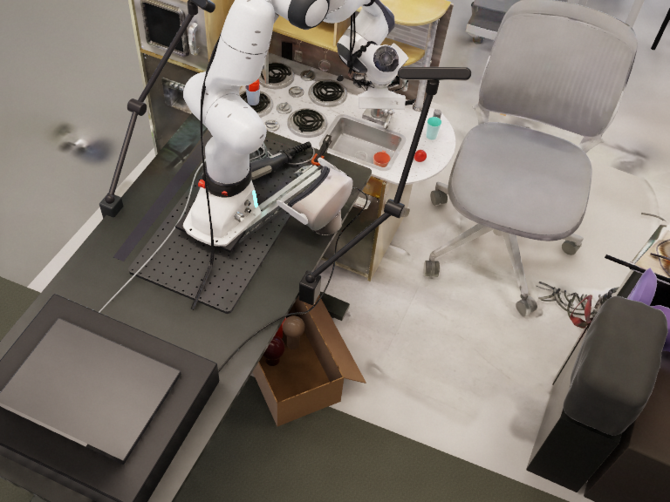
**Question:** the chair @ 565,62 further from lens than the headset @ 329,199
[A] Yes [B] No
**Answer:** [A] Yes

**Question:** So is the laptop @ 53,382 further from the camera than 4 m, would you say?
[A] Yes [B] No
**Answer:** [B] No

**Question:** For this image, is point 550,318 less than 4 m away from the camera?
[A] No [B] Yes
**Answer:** [B] Yes

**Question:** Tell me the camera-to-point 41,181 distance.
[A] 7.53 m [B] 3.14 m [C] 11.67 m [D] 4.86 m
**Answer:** [B] 3.14 m

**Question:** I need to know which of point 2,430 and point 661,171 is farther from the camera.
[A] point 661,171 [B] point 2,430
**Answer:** [A] point 661,171

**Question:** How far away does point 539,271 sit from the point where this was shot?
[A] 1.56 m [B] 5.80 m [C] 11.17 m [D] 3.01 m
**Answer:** [D] 3.01 m

